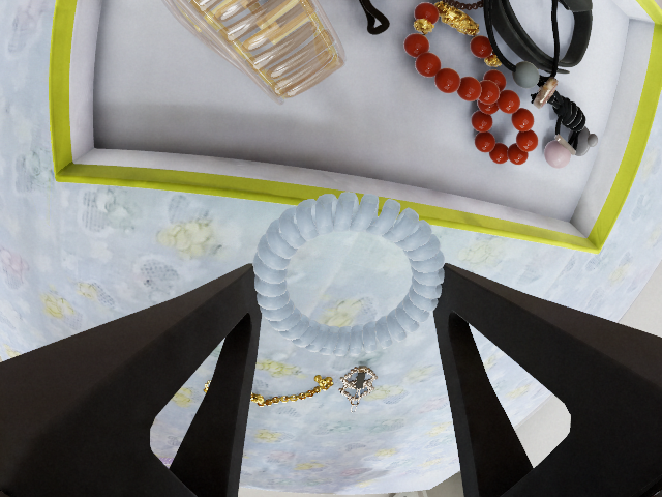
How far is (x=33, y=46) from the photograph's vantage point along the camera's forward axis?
0.09 meters

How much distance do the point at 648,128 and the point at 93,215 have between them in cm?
31.0

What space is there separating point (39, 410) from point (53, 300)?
0.22 m

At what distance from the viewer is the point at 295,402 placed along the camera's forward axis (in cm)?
23.3

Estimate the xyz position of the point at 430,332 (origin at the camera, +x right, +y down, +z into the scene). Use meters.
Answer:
(0.068, 0.057, 0.209)

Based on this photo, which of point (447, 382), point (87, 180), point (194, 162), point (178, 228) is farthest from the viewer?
point (178, 228)

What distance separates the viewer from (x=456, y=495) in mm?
1351

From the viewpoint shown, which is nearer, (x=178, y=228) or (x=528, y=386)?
(x=178, y=228)

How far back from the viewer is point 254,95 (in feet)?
0.40

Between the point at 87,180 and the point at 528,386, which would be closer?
the point at 87,180

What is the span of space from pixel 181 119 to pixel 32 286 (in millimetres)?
164

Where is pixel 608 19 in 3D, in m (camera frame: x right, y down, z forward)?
(0.165, -0.136, 0.106)

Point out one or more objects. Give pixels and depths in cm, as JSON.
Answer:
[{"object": "gold chain bracelet", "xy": [326, 381], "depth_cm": 21.9}, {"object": "black cord hair tie", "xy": [532, 77], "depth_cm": 10.5}, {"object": "blue spiral hair tie", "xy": [423, 259], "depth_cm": 7.7}, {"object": "red bead bracelet", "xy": [416, 45], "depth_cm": 10.6}, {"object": "grey bear hair tie", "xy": [579, 137], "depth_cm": 13.1}]

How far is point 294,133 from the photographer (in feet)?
0.44

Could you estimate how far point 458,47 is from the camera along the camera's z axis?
11.9 cm

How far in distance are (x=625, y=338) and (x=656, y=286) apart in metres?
1.27

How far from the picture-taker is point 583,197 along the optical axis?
164mm

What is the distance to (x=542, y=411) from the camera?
1158 millimetres
